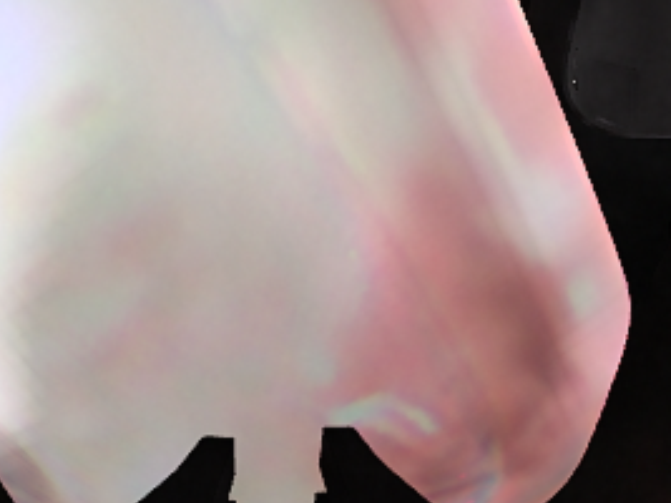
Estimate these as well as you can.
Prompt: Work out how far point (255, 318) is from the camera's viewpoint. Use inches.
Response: 3.0 in

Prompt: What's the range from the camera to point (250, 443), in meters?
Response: 0.084 m

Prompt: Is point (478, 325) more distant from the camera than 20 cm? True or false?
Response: False

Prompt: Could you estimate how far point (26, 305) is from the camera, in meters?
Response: 0.077 m

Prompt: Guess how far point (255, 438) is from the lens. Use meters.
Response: 0.084 m

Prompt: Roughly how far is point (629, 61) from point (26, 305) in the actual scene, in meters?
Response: 0.367 m

